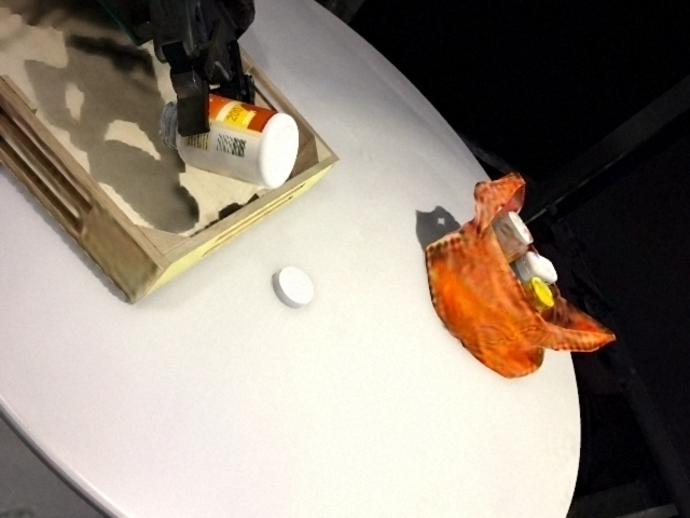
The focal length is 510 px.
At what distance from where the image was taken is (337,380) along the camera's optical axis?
46.1cm

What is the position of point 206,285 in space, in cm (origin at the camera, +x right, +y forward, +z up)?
(-11.4, 42.2, -2.2)

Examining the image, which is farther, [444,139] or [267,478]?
[444,139]

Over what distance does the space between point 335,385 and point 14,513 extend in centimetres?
106.6

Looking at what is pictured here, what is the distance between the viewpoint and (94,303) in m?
0.35

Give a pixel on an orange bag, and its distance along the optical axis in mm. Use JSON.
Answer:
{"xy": [490, 318], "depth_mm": 589}

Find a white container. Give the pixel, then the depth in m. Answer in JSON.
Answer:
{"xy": [252, 152], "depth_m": 0.348}

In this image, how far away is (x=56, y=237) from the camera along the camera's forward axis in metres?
0.36

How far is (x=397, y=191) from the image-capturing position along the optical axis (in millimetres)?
727

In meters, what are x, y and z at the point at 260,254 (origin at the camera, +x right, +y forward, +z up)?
(-0.080, 0.482, 0.005)

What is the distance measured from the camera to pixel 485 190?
0.64 meters

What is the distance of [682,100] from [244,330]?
1.38m

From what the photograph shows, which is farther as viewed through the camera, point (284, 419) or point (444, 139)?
point (444, 139)

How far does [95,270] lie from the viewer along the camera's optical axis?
1.199ft

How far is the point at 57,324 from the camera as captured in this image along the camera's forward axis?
32.9 cm

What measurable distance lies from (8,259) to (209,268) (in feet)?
0.48

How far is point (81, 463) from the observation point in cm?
29.6

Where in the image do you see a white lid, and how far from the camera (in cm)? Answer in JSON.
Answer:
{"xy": [297, 290], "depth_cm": 47.2}

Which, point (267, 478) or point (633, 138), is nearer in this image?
point (267, 478)

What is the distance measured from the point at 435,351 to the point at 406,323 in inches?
1.84
